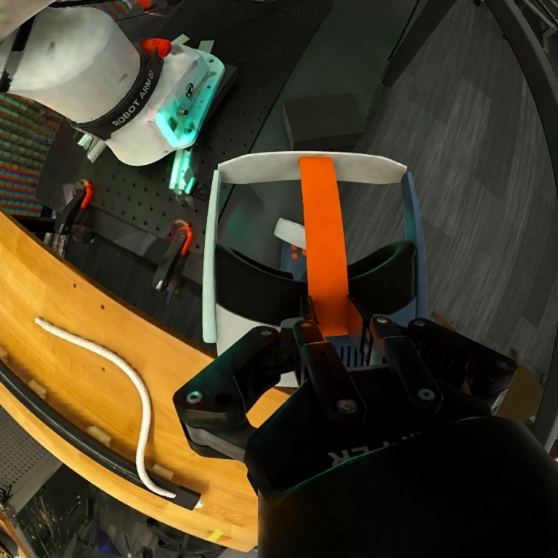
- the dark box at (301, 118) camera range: 14 in
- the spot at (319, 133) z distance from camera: 14 in
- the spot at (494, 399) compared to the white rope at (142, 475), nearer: the spot at (494, 399)
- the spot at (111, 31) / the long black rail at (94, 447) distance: 27 in
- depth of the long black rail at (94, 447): 16 in
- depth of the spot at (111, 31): 5 in
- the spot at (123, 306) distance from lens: 17 in
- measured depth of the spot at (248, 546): 20 in
